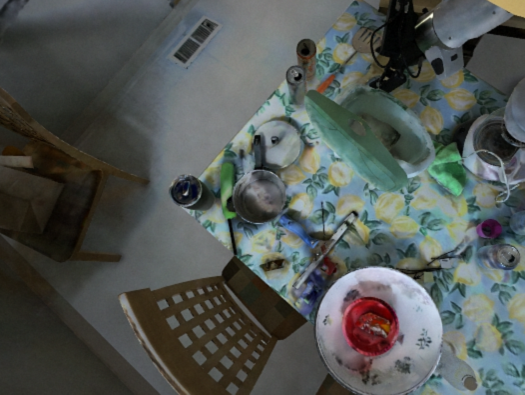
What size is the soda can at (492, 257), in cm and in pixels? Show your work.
Real size ≈ 11.4 cm
Edge pixels: (476, 257), (520, 257)
Size in the image = 520 - 476 = 44 px
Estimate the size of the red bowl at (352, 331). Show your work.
Real size ≈ 14.8 cm
Edge pixels: (370, 297), (370, 356)
Size in the image = 356 - 297 = 59 px
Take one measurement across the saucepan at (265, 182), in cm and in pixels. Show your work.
Real size ≈ 13.3 cm
Edge pixels: (244, 174), (286, 191)
Size in the image = √((286 - 244)² + (191 - 174)²) = 45 px
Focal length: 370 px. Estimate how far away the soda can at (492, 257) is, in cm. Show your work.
Distance = focal length × real size / size in the image = 370 × 11.4 / 44 = 95.9 cm
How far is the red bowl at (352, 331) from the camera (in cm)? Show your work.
Distance = focal length × real size / size in the image = 370 × 14.8 / 59 = 92.8 cm
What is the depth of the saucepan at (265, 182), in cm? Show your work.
Distance = focal length × real size / size in the image = 370 × 13.3 / 45 = 109.4 cm
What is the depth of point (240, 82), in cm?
204.8
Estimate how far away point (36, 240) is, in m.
1.516
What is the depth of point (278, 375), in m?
1.752
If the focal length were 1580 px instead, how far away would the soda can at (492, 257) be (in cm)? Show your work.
Distance = focal length × real size / size in the image = 1580 × 11.4 / 44 = 409.4 cm
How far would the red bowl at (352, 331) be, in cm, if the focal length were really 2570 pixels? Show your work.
Distance = focal length × real size / size in the image = 2570 × 14.8 / 59 = 644.7 cm
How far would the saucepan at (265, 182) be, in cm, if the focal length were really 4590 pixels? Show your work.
Distance = focal length × real size / size in the image = 4590 × 13.3 / 45 = 1356.6 cm
